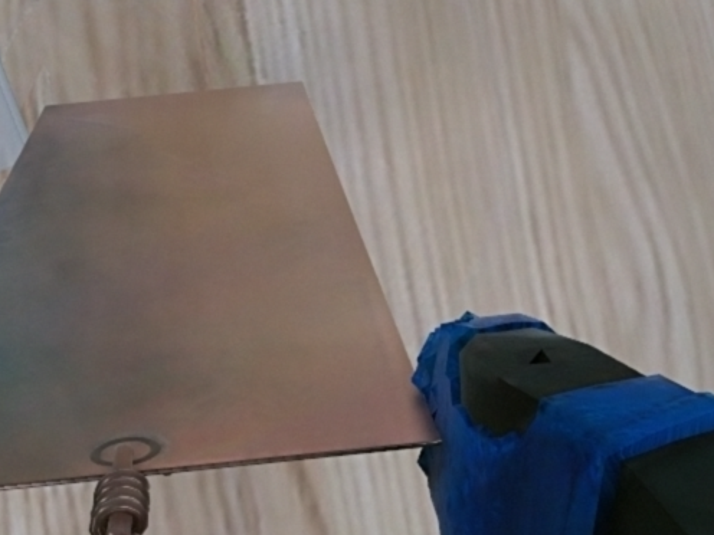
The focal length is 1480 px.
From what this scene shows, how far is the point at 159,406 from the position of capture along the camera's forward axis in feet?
0.383

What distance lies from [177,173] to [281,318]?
6.3 centimetres

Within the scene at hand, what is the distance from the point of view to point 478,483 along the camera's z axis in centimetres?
10.3

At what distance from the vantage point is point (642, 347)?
0.356 metres

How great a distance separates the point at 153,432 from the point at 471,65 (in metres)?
0.261

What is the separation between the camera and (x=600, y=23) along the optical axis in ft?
1.196

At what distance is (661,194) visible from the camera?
36.1 centimetres

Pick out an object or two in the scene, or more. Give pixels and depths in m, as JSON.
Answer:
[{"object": "metal sheet", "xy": [156, 278], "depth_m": 0.150}]

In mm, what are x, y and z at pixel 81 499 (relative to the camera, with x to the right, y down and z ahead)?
(-65, 54, 345)

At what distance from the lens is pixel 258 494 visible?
0.348 m

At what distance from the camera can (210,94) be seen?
245 mm

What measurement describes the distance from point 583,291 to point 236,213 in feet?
0.648

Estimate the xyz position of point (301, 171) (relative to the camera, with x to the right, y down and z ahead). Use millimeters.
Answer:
(-7, -12, 189)

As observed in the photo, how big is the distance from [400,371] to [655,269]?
0.248 meters

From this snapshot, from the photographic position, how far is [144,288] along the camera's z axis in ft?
0.482
